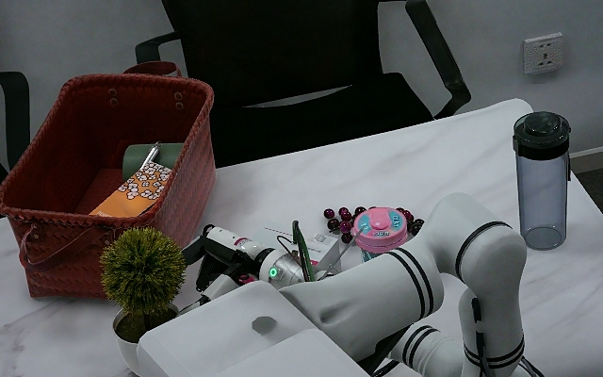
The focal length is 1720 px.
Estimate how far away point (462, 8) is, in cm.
361.0
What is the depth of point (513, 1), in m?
3.63
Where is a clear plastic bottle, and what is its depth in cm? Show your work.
Position in the image: (549, 145)
Endpoints: (517, 180), (568, 180)
Size in pixels = 568 − 517 = 51 px
Physical size ≈ 7.3 cm
Depth = focal length × physical size ÷ size in pixels = 1720 × 7.3 ÷ 51 = 246.2 cm
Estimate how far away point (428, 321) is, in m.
2.46
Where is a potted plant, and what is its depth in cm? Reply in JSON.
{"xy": [148, 272], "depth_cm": 229.2}
